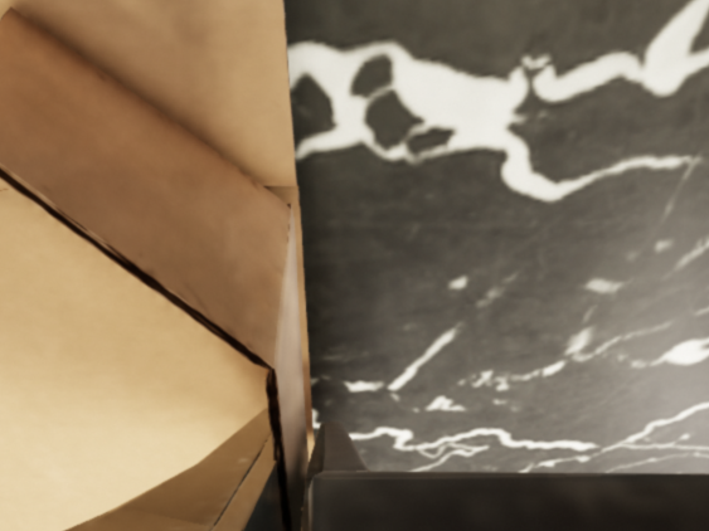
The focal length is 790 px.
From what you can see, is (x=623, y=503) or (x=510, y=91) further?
(x=510, y=91)

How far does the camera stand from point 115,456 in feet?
0.472

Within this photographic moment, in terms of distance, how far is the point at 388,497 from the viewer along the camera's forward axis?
21 millimetres

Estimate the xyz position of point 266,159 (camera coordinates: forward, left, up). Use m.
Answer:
(0.100, 0.011, 0.013)

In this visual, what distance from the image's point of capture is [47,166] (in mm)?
73

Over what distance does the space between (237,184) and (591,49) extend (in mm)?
46

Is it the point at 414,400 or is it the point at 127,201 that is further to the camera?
the point at 414,400

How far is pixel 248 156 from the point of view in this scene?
10.0 cm

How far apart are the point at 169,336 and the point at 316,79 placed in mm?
49

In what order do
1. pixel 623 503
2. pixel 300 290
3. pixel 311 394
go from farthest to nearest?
pixel 311 394
pixel 300 290
pixel 623 503

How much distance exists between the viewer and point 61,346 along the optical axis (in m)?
0.124

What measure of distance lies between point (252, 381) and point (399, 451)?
0.036m

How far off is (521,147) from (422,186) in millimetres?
14

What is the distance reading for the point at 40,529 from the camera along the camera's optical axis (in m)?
0.161

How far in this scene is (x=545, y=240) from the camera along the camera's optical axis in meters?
0.115

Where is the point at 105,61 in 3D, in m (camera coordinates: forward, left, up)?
(0.089, 0.028, 0.023)

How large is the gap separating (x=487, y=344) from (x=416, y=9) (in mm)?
59

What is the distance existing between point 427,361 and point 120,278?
5.2 centimetres

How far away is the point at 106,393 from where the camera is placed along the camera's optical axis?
13.2cm

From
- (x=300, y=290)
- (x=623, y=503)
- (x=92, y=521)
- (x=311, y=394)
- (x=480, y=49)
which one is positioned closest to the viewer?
(x=623, y=503)

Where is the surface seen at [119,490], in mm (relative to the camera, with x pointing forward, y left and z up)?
(151, 45, -43)

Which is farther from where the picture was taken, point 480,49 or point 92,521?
point 480,49

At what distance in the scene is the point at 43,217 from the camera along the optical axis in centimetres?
10.7
